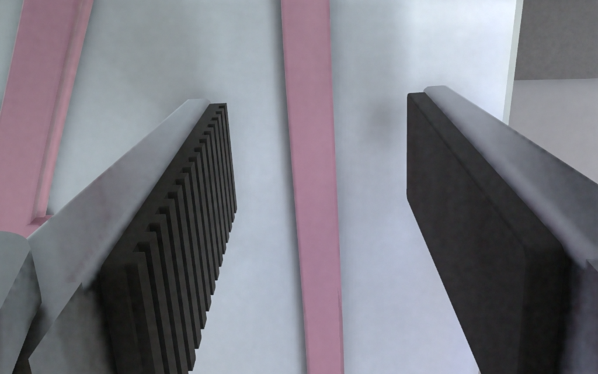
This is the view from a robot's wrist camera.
The lateral offset of the hanger seen at (312, 228) from the gripper fingertips is 0.1 cm left.
To point right at point (58, 90), I need to shift 5.3 cm left and 0.8 cm up.
The hanger seen at (312, 228) is at a depth of 13.5 cm.
Depth aside, aligning with point (303, 115) needs a move of 0.3 cm left and 0.3 cm up.
The TCP, moving up or down in the tool frame to center on the hanger seen at (312, 228), needs to go 2.2 cm down.
Right now, point (333, 150) is 1.7 cm from the gripper tips.
The remaining forward travel before the fingers are even with point (303, 115) is 1.5 cm.
